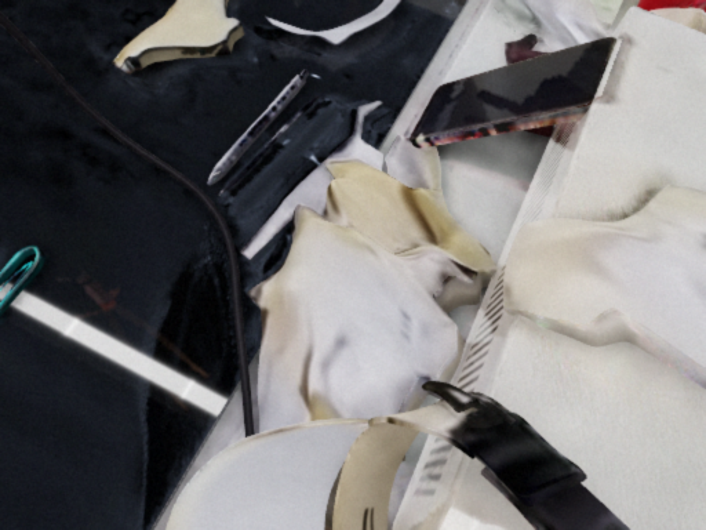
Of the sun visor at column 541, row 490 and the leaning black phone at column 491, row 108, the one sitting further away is the leaning black phone.
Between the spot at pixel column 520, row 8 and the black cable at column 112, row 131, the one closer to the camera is the black cable at column 112, row 131.
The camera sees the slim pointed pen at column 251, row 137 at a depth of 412 mm.
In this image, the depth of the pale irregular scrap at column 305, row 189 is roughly 405 mm.
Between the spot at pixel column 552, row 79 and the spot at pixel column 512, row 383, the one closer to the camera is the spot at pixel column 512, row 383.
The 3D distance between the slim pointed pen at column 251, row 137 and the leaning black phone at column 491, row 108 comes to 191 mm.
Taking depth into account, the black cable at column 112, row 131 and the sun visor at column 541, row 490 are 365 mm apart.
